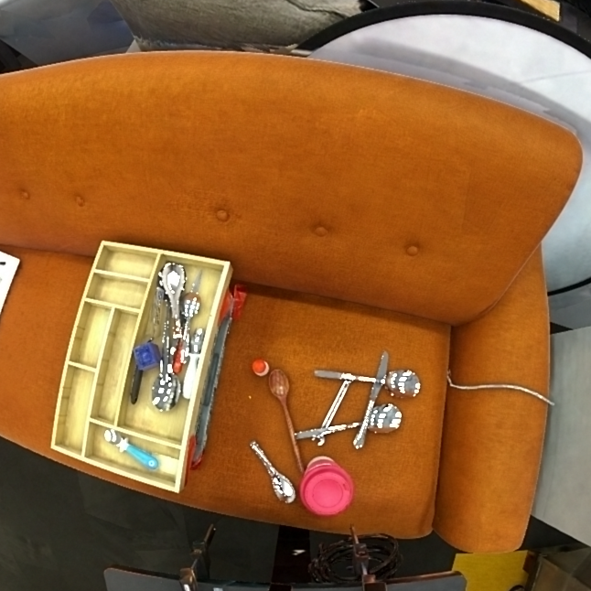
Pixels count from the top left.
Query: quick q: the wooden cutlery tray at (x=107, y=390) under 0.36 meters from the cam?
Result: no
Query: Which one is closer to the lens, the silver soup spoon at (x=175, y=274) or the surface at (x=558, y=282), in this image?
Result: the silver soup spoon at (x=175, y=274)
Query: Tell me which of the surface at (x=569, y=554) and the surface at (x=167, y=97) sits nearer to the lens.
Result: the surface at (x=167, y=97)
